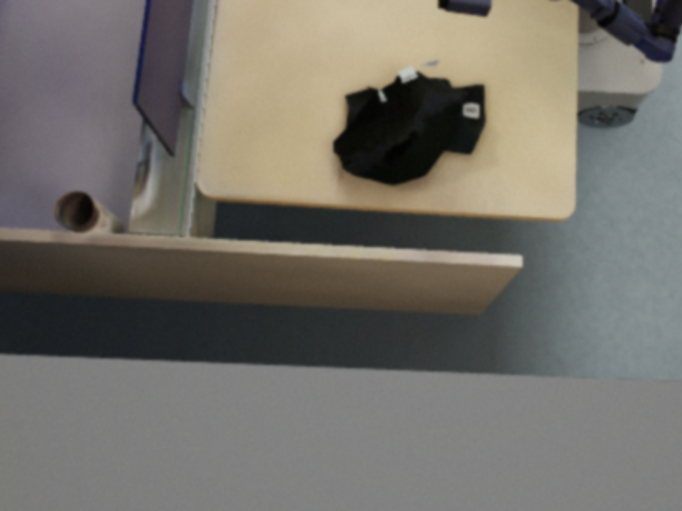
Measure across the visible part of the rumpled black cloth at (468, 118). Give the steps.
True size ≈ 17.8 cm
Edge pixels: (462, 153), (475, 84)
Size in pixels = √((475 − 462)² + (153 − 84)²) = 70 px
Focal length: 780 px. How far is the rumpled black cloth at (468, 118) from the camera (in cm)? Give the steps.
Distance from the camera = focal length × true size ÷ size in pixels = 780 × 17.8 ÷ 70 = 198.3 cm
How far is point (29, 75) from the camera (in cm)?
188.4
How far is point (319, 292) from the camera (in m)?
2.212
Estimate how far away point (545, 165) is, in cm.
188.3
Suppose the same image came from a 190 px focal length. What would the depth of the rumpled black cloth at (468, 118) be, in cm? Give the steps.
Distance from the camera = focal length × true size ÷ size in pixels = 190 × 17.8 ÷ 70 = 48.3 cm
